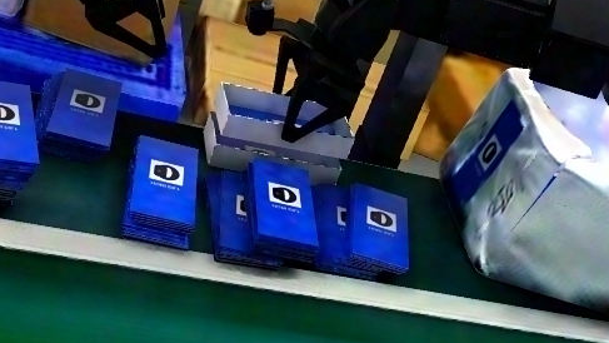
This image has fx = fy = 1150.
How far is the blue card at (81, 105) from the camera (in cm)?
113.1
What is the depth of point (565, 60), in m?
1.196
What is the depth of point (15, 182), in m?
1.018
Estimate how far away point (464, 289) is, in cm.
121.3
